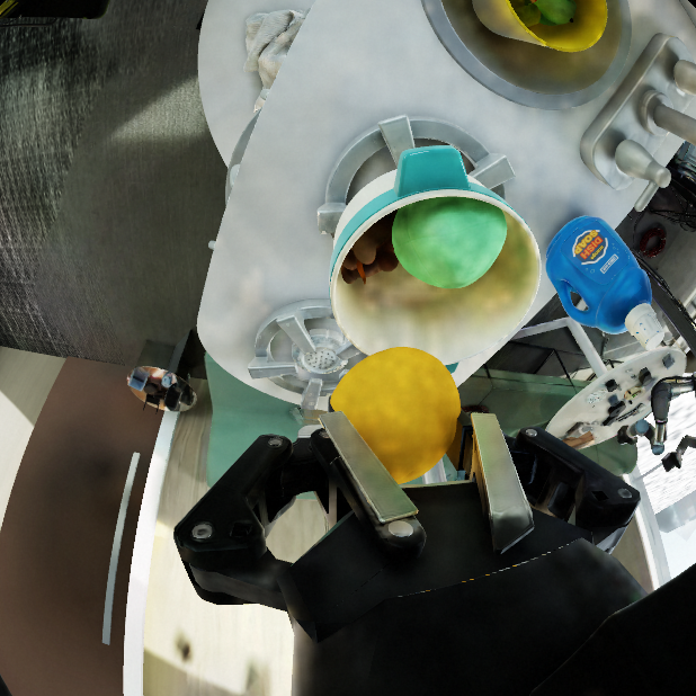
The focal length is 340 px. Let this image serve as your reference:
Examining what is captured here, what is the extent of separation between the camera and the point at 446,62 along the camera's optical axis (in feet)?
0.49

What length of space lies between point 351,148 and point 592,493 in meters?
0.21

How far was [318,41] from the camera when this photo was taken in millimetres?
140

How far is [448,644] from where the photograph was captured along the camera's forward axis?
1.13 inches

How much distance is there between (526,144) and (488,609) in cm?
26.1

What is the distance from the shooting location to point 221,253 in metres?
0.25

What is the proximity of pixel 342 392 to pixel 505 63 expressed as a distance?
26.8 centimetres

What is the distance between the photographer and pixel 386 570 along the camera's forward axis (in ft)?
0.20

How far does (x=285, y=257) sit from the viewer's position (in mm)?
255

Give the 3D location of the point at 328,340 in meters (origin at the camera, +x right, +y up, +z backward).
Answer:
(-0.018, 0.007, -0.313)

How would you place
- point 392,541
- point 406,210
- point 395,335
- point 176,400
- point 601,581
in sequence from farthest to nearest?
1. point 176,400
2. point 395,335
3. point 406,210
4. point 392,541
5. point 601,581

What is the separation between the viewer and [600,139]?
6.36 inches

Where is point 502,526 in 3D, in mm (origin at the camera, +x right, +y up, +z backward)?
(34, -39, -62)

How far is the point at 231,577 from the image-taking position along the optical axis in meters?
0.06

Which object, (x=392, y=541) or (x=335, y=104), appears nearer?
(x=392, y=541)

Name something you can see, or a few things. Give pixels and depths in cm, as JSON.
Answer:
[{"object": "blue bottle", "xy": [574, 268], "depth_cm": 21.4}]

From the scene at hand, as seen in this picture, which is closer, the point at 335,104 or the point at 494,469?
the point at 494,469

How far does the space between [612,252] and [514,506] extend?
22.1 centimetres
